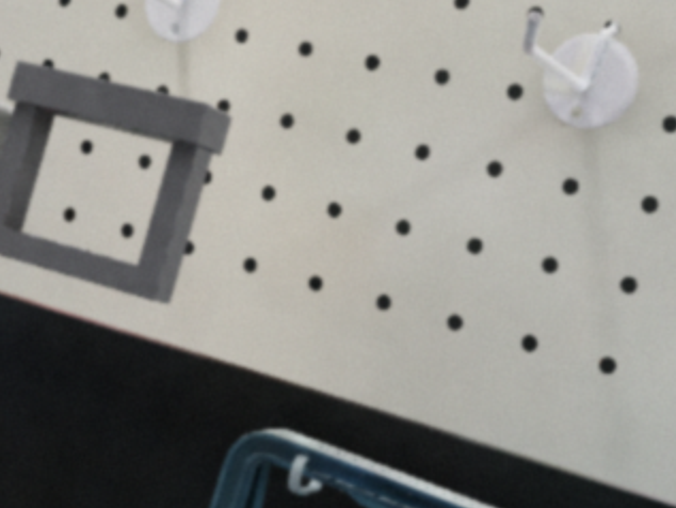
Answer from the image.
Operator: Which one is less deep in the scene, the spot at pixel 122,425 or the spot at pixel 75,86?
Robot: the spot at pixel 75,86
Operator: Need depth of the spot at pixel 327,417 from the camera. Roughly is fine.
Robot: 56 cm
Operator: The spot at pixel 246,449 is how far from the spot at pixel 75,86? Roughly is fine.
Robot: 13 cm
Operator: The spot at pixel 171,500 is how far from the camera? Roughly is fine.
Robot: 59 cm
